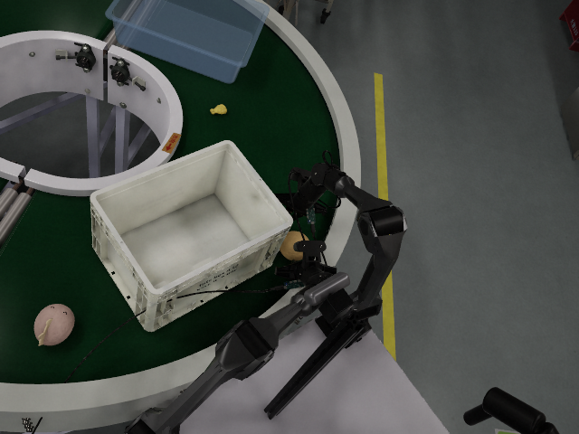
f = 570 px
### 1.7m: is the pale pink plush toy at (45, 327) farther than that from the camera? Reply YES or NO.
NO

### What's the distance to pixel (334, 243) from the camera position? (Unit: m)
1.65

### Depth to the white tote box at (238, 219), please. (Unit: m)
1.61

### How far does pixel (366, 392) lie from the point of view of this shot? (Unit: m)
1.50

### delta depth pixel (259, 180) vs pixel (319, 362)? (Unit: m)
0.39

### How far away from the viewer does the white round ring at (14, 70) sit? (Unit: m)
1.82

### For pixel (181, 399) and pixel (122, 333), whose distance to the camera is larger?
pixel (122, 333)

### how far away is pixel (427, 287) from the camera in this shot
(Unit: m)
2.70

